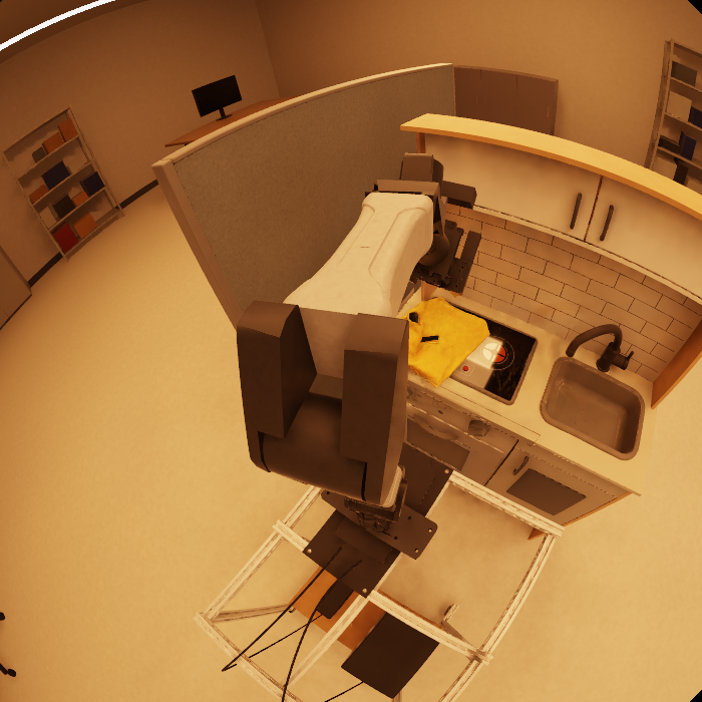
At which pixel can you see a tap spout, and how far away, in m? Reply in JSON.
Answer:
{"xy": [617, 341], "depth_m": 0.538}

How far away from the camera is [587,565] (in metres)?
0.85

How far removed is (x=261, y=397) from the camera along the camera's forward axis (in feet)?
0.61

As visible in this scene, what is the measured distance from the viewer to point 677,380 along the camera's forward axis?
0.44m

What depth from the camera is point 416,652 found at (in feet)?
1.88

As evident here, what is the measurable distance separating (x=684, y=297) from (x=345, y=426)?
2.211 feet

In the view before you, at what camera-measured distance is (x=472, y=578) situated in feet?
3.05

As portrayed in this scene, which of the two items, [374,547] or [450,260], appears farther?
[374,547]

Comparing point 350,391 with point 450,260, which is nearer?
point 350,391

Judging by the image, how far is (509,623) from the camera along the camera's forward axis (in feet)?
1.30

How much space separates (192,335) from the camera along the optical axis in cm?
186.9

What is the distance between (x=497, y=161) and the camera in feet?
1.45

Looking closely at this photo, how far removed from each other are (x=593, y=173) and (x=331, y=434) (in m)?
0.50

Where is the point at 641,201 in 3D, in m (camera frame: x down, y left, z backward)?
(-0.214, -0.417, -0.325)

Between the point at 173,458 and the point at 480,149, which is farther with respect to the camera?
the point at 173,458

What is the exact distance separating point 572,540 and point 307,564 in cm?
98.0

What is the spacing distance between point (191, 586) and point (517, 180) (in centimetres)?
159.1

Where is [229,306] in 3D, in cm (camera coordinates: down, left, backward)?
(-8.1, 22.1, -58.5)
